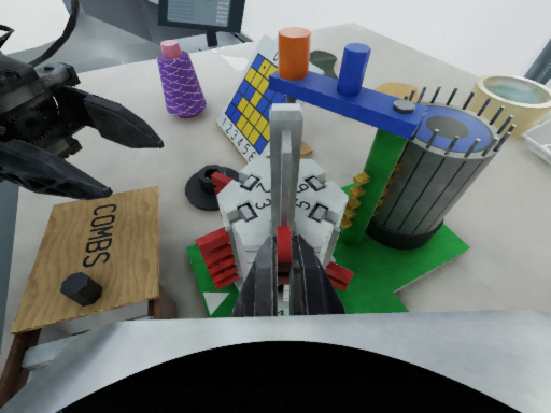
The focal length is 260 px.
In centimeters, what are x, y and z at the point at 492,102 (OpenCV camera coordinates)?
(31.9, -15.3, 38.3)

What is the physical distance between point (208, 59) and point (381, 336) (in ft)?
2.217

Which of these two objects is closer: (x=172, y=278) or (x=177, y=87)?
(x=172, y=278)

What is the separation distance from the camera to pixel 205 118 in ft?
1.407

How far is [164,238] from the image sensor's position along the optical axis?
280mm

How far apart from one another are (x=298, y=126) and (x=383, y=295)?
191 millimetres

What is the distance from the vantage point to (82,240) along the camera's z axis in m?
0.219

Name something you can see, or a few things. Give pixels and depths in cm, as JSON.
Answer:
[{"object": "model machine", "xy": [408, 237], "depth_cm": 23.9}, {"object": "purple cone", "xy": [188, 101], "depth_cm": 40.1}]

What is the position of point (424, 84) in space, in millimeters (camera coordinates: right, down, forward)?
(292, -239, 509)

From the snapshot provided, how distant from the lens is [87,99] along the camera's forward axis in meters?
0.159

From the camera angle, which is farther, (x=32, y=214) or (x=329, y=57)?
(x=329, y=57)

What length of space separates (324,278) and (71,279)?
17.6 centimetres

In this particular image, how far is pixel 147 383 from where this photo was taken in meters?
0.019

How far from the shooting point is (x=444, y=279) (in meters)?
0.252

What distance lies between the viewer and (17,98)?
0.145 metres

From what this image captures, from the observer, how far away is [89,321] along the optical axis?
8.11 inches

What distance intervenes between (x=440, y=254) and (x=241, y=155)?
261 mm

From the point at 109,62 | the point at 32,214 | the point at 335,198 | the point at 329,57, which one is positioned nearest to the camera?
the point at 335,198
